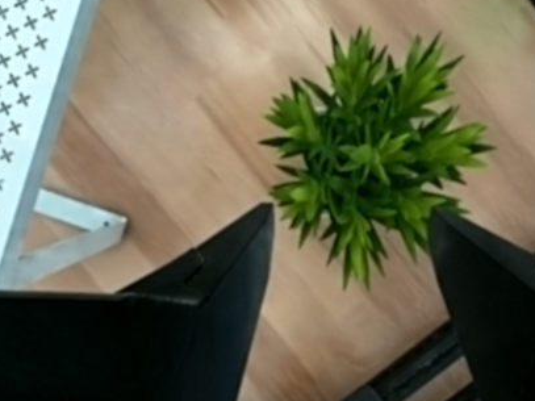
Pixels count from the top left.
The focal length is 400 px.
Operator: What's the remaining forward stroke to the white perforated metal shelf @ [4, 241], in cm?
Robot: 4.9
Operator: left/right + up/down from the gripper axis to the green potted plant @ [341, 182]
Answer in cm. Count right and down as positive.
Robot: 0.4, 3.9
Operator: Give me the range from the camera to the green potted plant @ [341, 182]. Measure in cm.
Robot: 23.3
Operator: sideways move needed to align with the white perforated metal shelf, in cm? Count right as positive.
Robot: -15.0
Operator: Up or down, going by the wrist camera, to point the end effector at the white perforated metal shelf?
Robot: down
